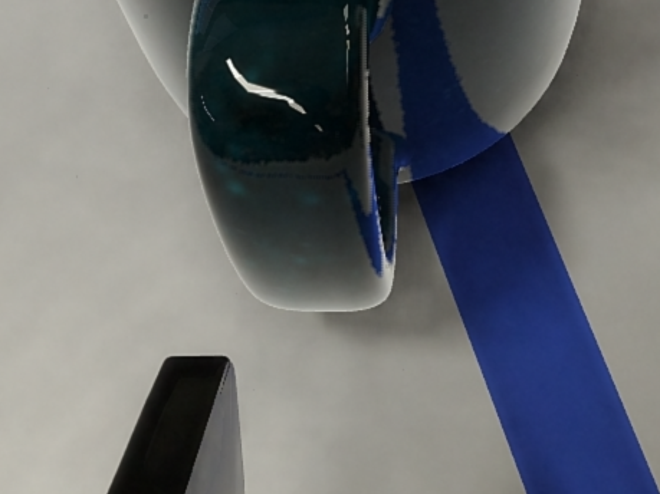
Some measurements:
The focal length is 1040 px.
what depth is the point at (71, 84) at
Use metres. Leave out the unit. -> 0.241
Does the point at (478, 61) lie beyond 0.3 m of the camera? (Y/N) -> N
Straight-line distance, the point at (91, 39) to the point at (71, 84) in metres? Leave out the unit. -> 0.012
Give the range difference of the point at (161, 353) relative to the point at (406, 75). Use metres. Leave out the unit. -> 0.037
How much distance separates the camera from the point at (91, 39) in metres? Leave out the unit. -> 0.244
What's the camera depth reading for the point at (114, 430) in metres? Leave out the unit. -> 0.209
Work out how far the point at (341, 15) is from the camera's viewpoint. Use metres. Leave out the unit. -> 0.140
